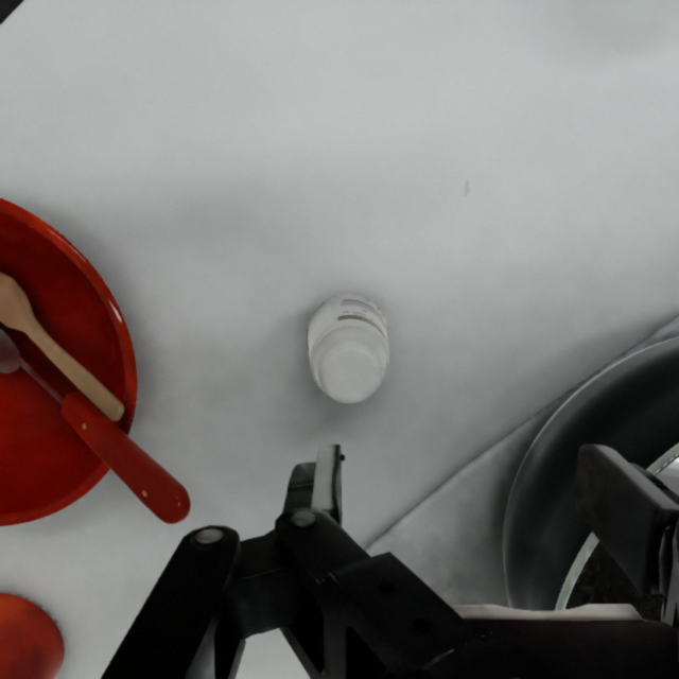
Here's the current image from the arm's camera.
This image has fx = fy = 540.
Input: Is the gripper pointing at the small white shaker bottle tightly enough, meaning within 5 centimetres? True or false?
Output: True
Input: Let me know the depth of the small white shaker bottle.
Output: 22.7 centimetres
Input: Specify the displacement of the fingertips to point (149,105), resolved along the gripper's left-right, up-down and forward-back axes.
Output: Left 13.1 centimetres, up 12.5 centimetres, forward 13.9 centimetres
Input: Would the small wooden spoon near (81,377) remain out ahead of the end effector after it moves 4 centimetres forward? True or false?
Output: True
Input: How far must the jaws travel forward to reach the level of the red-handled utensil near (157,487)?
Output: 5.0 centimetres
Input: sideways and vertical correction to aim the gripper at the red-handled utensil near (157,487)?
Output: Left 11.0 centimetres, down 3.6 centimetres
